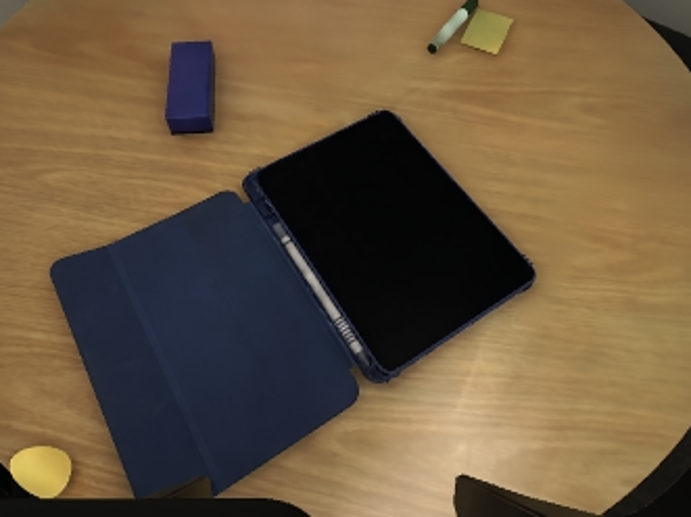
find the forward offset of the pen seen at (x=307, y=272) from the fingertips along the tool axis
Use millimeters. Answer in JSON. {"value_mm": 316}
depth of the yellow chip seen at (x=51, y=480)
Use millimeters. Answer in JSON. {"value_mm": 390}
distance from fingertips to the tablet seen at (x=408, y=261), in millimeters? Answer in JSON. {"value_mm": 348}
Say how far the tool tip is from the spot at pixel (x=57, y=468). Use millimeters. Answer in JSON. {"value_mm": 347}
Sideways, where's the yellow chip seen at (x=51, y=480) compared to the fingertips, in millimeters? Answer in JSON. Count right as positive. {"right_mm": -217}
